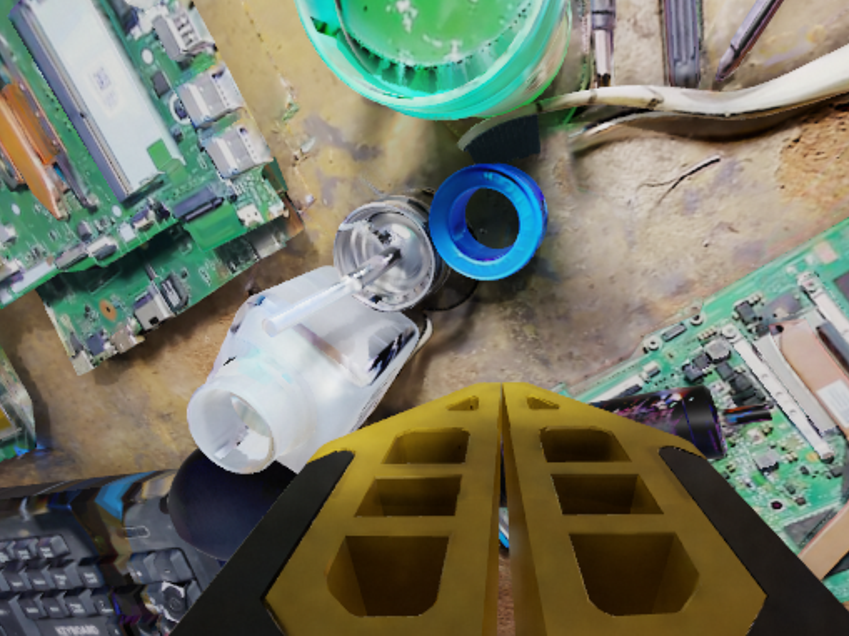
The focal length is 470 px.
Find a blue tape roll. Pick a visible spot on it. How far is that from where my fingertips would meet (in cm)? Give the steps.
Where the fingertips would meet: at (501, 404), depth ~ 9.7 cm
Blue tape roll: at (522, 197), depth ~ 15.7 cm
Ahead = object depth - fingertip depth = 15.7 - 9.7 = 6.0 cm
Right of the fingertips ~ 0.9 cm
Down from the fingertips ~ -5.2 cm
Distance = sqrt(ahead**2 + right**2 + down**2) = sqrt(6.0**2 + 0.9**2 + (-5.2)**2) = 8.0 cm
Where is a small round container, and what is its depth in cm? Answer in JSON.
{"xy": [397, 254], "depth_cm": 17.9}
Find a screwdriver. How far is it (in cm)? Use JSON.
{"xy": [688, 60], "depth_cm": 14.4}
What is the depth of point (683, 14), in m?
0.14
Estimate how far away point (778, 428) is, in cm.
17.0
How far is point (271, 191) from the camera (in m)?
0.16
